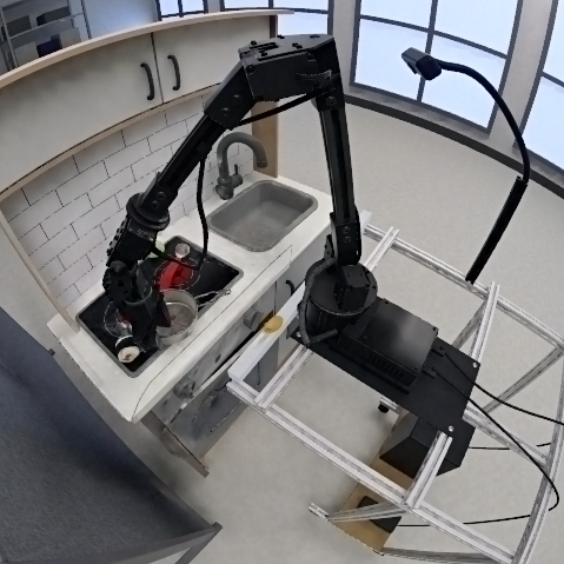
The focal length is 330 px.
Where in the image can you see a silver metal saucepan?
(186, 324)

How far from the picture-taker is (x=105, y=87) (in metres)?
0.365

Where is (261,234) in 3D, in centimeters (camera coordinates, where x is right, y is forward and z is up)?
(-4.7, 79.3, 11.4)

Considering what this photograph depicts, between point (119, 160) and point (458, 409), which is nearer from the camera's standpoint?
point (458, 409)

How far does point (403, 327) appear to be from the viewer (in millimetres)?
433

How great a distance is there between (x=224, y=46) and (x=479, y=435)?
1.447 m

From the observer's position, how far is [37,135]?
0.316 m

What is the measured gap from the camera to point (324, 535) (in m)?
0.823

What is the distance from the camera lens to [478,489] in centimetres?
90.1

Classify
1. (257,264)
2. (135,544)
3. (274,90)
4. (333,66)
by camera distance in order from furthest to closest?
(257,264) → (135,544) → (333,66) → (274,90)

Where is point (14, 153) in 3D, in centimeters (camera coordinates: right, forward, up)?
(-32.9, 29.9, 17.1)

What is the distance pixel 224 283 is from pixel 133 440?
80.2cm

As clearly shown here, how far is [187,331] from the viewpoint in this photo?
49.8 centimetres

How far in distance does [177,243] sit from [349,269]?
0.408m

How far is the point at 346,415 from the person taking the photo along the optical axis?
1.108 m

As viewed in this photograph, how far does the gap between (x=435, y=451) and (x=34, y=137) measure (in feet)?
2.184

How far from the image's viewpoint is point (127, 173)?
0.543m

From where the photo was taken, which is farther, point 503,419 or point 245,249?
point 503,419
